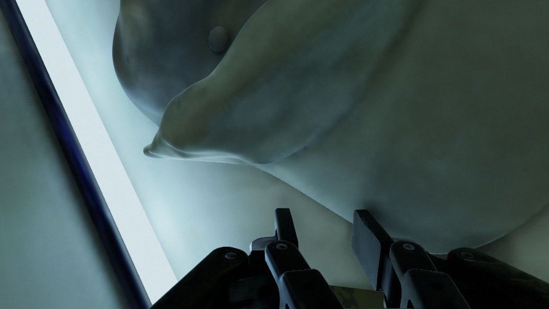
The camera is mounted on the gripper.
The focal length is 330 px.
The spot at pixel (261,185) or the spot at pixel (22,181), which one's closer? Reply in plain English.
=> Depth-wise, of the spot at pixel (22,181) and the spot at pixel (261,185), the nearer is the spot at pixel (261,185).
Tell me which of the spot at pixel (405,223) and the spot at pixel (296,190) is more distant from the lens. Reply in plain English.
=> Ranking the spot at pixel (405,223) and the spot at pixel (296,190) by depth, the farther comes out as the spot at pixel (296,190).
Can you tell how far the spot at pixel (542,240) is from the camera? Reply in plain English.
=> The camera is separated from the spot at pixel (542,240) by 133 mm.
Camera-to-spot at pixel (301,237) range? Reply in plain English.
=> The distance from the camera to the spot at pixel (301,237) comes out to 205 mm.
